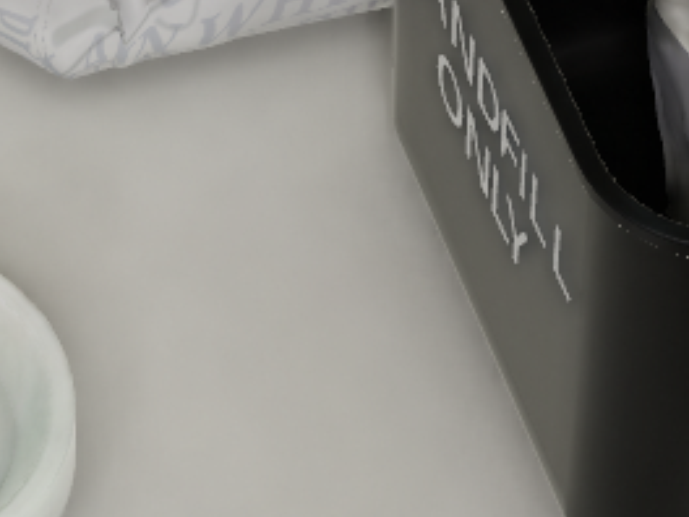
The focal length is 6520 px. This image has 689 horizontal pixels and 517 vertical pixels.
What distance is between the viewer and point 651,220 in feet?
4.619

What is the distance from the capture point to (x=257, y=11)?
1.626 meters

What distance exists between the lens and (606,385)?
1475mm

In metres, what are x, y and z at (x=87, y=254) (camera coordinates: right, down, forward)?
(-0.063, -0.001, 1.600)

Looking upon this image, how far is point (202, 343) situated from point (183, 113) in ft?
0.229

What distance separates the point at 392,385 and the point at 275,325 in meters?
0.033

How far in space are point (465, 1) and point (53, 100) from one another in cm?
16.9

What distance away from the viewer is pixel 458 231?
1568 millimetres

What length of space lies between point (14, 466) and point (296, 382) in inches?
3.01

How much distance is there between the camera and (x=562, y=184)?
4.759 ft

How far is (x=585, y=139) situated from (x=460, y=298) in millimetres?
183

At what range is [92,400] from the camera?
1575 millimetres

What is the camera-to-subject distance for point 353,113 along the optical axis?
64.15 inches

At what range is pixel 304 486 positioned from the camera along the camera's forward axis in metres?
1.563

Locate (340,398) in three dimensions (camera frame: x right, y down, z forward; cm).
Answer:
(-0.1, 3.4, 157.9)

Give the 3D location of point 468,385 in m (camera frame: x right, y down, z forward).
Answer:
(0.030, 0.031, 1.583)

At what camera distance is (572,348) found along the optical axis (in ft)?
4.871
